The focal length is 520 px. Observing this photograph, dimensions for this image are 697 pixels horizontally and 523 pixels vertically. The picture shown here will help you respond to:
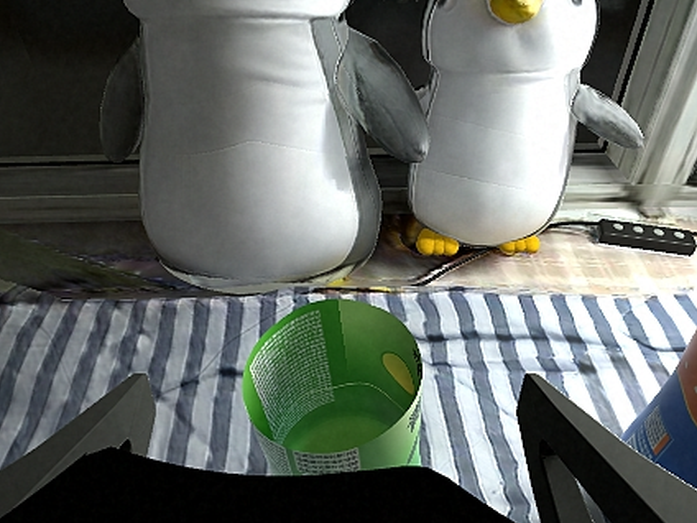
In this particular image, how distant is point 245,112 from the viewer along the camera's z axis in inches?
12.01

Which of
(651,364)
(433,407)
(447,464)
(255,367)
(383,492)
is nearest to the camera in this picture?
(383,492)

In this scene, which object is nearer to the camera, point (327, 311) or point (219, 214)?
point (327, 311)

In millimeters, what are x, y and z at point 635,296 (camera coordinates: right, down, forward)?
(195, 23, 360)

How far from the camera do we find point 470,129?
0.353m

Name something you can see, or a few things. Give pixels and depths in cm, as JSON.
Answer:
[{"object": "large white penguin plush", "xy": [295, 198], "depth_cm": 34.2}, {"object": "small white penguin plush", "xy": [482, 104], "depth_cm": 34.2}]

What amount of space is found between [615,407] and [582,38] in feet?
0.720

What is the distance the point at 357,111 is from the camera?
1.030 ft

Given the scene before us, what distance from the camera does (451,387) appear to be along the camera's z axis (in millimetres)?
311

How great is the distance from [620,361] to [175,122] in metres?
0.309

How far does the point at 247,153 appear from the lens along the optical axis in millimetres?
321

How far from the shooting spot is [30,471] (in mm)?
87

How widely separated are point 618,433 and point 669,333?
87mm

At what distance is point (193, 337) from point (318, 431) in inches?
4.41

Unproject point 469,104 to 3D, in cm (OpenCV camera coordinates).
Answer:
(8.1, -10.6, 34.5)

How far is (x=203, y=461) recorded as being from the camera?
0.930 ft

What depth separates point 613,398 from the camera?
306mm

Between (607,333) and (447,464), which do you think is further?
(607,333)
